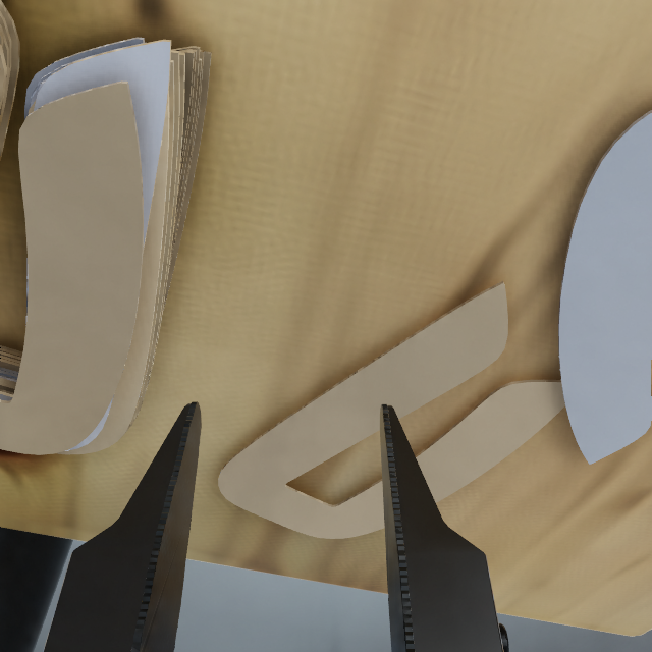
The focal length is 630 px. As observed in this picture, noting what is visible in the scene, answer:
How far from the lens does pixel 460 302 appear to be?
15.9cm

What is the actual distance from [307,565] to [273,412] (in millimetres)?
97

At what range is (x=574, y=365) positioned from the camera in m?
0.165

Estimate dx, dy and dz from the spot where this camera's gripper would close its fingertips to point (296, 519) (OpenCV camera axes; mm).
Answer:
(-3, 53, 101)

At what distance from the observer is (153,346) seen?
6.06 inches

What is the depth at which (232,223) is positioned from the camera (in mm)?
145

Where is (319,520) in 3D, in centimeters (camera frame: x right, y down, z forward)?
(-0.2, 7.0, 22.7)

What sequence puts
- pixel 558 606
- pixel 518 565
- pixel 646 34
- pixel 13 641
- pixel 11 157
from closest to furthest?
pixel 646 34
pixel 11 157
pixel 518 565
pixel 558 606
pixel 13 641

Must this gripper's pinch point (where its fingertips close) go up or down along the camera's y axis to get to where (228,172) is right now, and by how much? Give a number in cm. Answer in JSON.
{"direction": "up", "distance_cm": 5.0}

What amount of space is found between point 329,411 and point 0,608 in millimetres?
301

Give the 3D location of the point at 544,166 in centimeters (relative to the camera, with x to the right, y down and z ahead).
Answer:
(4.6, -3.3, 13.3)

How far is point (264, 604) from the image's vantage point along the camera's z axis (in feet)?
6.331

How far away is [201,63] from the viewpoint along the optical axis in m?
0.118

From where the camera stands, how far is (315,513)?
0.734 ft

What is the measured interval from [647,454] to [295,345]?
117 millimetres

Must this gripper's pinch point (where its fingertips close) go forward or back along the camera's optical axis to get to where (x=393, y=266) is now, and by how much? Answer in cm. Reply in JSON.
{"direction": "forward", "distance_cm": 2.6}

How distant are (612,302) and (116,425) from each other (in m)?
0.131

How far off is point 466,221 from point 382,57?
0.042 meters

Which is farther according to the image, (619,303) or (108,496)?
(108,496)

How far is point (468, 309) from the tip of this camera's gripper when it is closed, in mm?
56

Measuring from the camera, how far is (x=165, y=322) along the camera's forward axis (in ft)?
0.549

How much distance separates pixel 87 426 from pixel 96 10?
10.0cm

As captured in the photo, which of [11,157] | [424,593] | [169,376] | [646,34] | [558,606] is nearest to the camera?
[424,593]

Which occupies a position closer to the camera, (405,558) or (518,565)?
(405,558)

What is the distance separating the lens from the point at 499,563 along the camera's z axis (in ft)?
0.816

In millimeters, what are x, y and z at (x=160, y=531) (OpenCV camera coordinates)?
(-25, 32, 97)

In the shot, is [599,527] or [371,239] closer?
[371,239]
